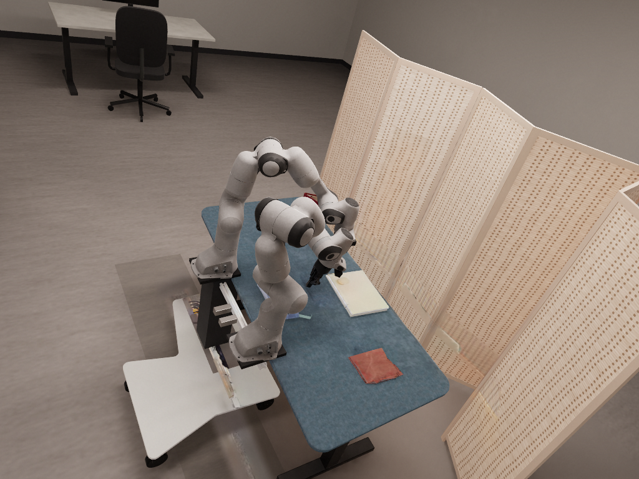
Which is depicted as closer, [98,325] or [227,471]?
[227,471]

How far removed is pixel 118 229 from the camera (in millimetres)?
3335

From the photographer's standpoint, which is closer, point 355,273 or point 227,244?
point 227,244

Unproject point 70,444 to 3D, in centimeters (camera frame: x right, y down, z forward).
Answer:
(-117.3, 96.7, 209.7)

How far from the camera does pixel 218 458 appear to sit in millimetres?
2208

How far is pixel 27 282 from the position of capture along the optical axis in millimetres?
2761

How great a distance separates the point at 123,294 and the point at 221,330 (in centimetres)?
87.4

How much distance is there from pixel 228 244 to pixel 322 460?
120.9cm

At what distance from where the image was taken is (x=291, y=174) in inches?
73.90

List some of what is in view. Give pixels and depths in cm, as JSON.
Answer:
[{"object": "reddish brown cloth", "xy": [369, 365], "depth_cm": 193.2}]

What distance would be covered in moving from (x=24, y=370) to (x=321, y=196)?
180.3 centimetres

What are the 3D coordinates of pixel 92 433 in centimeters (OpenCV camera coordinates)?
(-110.2, 94.1, 215.9)

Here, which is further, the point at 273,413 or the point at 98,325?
the point at 98,325

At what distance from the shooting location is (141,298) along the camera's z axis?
2.877 meters

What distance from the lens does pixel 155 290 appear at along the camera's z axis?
2953 millimetres

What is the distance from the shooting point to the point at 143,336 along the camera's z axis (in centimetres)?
265.6

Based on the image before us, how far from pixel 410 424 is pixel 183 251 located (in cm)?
196.9

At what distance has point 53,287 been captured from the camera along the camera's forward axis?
2775 millimetres
